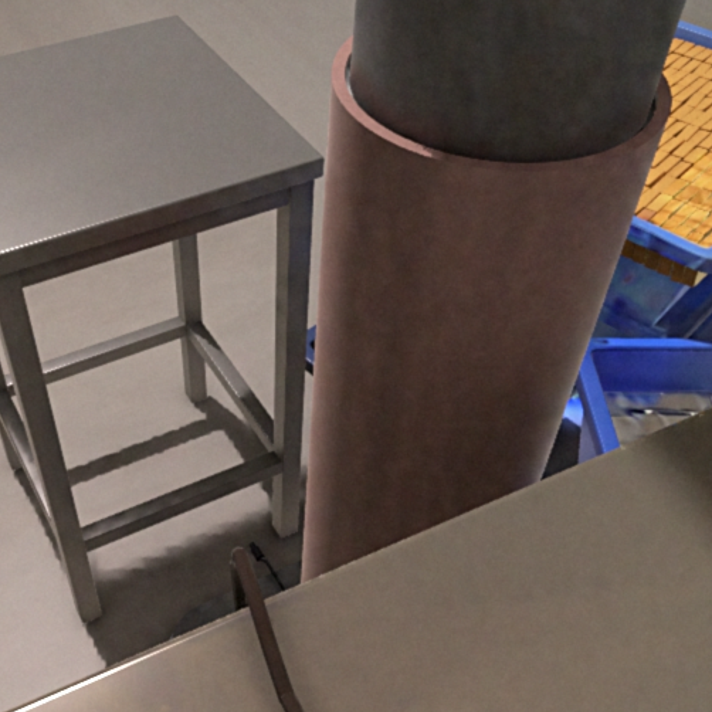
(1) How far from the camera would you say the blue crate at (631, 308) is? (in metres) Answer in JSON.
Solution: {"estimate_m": 1.41}
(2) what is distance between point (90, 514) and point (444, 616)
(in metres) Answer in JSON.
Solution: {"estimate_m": 1.07}
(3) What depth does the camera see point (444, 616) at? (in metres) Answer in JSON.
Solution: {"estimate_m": 0.31}
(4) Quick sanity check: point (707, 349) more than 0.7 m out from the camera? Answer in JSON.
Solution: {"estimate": true}
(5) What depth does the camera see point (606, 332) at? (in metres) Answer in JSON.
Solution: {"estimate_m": 1.56}
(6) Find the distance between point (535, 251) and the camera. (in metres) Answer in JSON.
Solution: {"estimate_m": 0.50}
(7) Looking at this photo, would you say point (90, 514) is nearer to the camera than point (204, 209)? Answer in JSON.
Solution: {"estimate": false}
